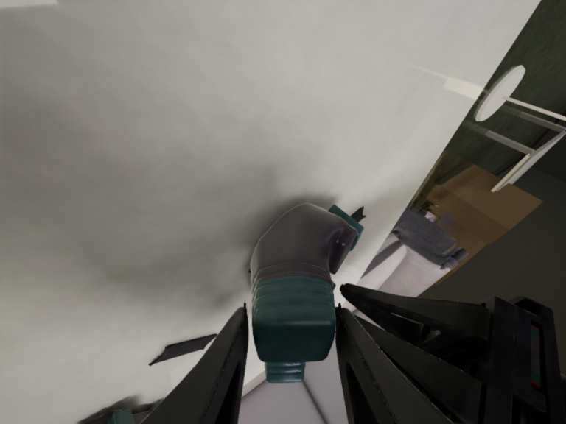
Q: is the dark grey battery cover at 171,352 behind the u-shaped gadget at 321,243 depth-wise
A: Yes
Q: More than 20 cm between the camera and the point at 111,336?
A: No
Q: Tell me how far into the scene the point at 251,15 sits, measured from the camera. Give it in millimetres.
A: Maybe 62 mm.
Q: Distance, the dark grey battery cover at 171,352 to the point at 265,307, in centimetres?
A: It comes to 14.7 cm.
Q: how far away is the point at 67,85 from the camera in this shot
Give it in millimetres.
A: 51 mm.
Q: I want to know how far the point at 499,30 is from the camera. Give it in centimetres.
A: The depth is 13.2 cm.
